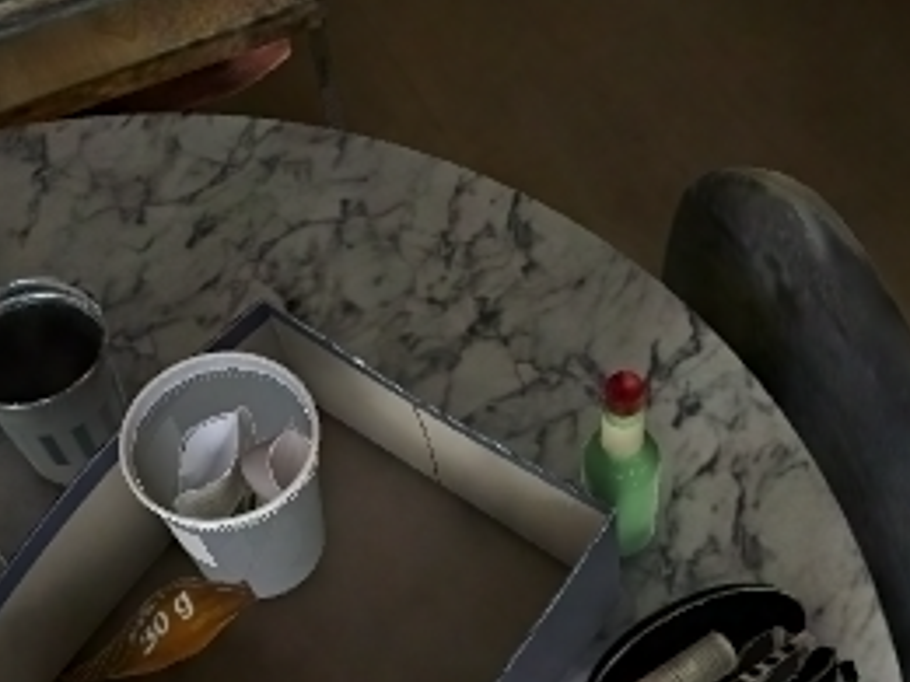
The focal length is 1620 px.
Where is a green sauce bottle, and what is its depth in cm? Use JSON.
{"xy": [631, 470], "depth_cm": 96.2}
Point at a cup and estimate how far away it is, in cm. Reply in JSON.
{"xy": [12, 330], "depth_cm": 104.4}
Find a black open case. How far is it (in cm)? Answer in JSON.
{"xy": [649, 648], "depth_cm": 99.7}
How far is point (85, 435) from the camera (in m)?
1.04
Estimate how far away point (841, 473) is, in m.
1.15
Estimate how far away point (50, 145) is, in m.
1.23
